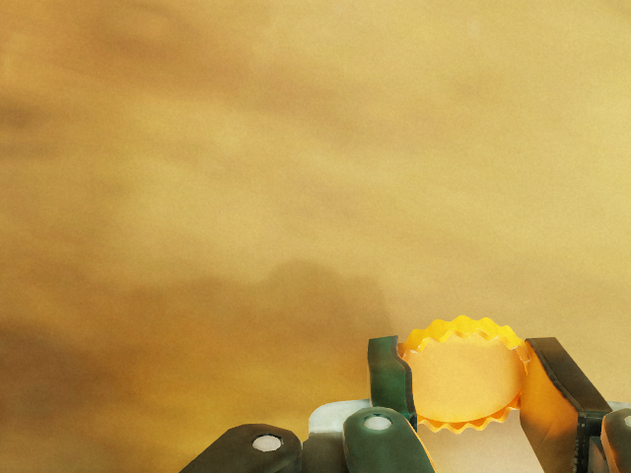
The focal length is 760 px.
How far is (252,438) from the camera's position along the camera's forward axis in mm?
121

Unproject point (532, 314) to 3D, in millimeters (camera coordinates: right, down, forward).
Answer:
(65, 24, 229)

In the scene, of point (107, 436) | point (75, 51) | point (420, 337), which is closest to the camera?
point (420, 337)

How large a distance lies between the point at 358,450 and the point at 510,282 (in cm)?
12.7

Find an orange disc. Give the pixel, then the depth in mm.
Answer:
(463, 368), 168 mm

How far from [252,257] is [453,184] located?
0.217ft

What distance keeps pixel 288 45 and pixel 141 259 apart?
79 millimetres

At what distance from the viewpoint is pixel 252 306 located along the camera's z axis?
213 mm

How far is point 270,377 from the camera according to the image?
0.687ft

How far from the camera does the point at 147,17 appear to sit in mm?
225

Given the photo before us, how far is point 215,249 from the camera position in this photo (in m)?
0.214

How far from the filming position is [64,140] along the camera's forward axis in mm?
212

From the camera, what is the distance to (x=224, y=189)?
0.716ft

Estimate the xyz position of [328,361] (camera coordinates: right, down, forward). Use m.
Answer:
(0.004, 0.035, 0.214)

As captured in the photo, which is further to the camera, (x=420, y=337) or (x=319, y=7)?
(x=319, y=7)

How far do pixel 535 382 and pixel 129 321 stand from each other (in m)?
0.107

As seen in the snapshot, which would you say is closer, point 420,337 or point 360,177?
point 420,337

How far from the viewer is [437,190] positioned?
23.2cm
